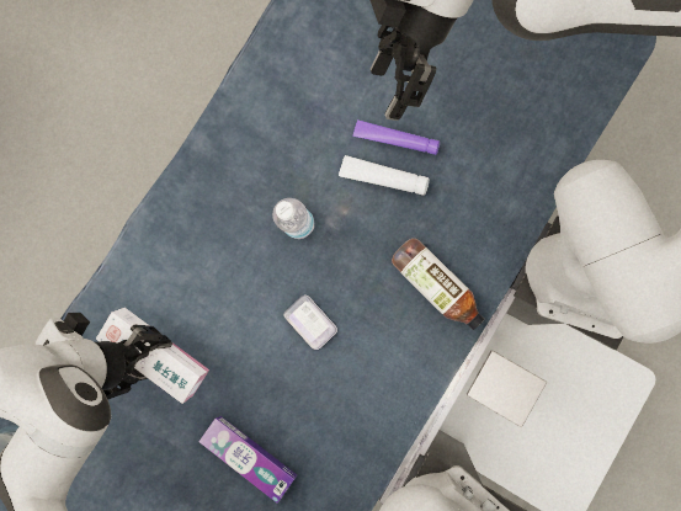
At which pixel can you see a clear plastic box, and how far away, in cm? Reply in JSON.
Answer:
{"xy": [320, 330], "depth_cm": 123.3}

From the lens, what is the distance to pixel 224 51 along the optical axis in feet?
7.015

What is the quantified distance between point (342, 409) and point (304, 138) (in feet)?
1.751

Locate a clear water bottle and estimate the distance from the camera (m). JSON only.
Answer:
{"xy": [298, 228], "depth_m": 1.168}

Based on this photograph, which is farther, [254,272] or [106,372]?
[254,272]

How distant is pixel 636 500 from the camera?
1.853m

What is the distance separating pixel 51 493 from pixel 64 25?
72.37 inches

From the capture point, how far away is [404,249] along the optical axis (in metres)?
1.193

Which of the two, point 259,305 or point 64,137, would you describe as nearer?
point 259,305

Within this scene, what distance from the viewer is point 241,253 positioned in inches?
50.86

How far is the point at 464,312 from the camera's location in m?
1.175

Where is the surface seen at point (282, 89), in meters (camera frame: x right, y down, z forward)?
(-0.117, -0.338, 1.321)

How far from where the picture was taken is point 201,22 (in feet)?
7.082

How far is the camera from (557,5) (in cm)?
64.6

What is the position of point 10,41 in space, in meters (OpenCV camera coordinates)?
(-1.130, -0.734, 2.227)

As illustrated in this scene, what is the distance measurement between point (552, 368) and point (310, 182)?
2.908 feet

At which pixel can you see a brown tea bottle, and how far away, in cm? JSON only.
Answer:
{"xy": [419, 261], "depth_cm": 118.6}

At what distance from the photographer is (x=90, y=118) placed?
7.096ft

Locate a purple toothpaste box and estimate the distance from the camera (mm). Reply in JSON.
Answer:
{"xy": [240, 447], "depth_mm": 1214}

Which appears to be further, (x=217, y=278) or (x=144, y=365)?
(x=217, y=278)

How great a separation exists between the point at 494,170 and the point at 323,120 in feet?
1.154
